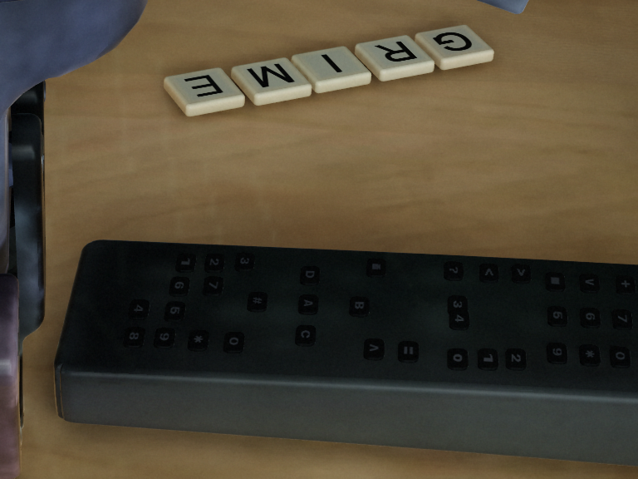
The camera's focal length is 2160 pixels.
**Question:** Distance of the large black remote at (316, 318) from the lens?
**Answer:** Roughly 50.3 centimeters from the viewpoint.

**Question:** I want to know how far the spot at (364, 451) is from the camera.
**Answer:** Estimated at 50.5 centimeters.

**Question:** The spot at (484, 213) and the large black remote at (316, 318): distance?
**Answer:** ~10.4 centimeters

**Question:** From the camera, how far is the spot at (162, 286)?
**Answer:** The spot at (162, 286) sits about 51.3 centimeters away.

